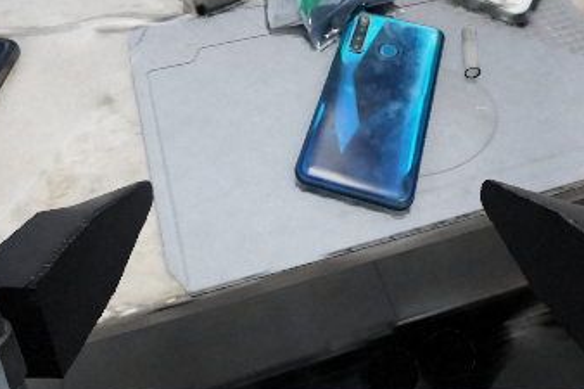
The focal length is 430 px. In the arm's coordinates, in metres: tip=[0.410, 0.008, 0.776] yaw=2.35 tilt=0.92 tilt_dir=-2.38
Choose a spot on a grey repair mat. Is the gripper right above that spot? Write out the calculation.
Grey repair mat: pixel (225, 177)
Where the gripper would land: (286, 375)
Offset right in the image ≈ -0.047 m
Offset up in the image ≈ 0.069 m
Image right, in the arm's axes = (cos(yaw), sin(yaw)) = (cos(2.35), sin(2.35)) = (-0.703, 0.711)
Image up, in the arm's axes = (-sin(yaw), cos(yaw)) = (-0.711, -0.703)
Move = offset right × image right + offset up × image up = -0.047 × (-0.703, 0.711) + 0.069 × (-0.711, -0.703) = (-0.016, -0.082) m
New position = tip + move = (0.410, 0.008) + (-0.016, -0.082) = (0.394, -0.074) m
Distance to move = √((-0.016)² + (-0.082)²) = 0.084 m
Lined up (within 0.02 m)? 0.084 ≥ 0.02, so no
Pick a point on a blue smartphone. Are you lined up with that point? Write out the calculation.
Blue smartphone: pixel (393, 78)
Where the gripper would land: (286, 375)
Offset right in the image ≈ 0.067 m
Offset up in the image ≈ 0.146 m
Image right, in the arm's axes = (cos(yaw), sin(yaw)) = (cos(2.35), sin(2.35)) = (-0.703, 0.711)
Image up, in the arm's axes = (-sin(yaw), cos(yaw)) = (-0.711, -0.703)
Move = offset right × image right + offset up × image up = 0.067 × (-0.703, 0.711) + 0.146 × (-0.711, -0.703) = (-0.151, -0.055) m
New position = tip + move = (0.410, 0.008) + (-0.151, -0.055) = (0.259, -0.047) m
Distance to move = √((-0.151)² + (-0.055)²) = 0.161 m
Lined up (within 0.02 m)? 0.161 ≥ 0.02, so no
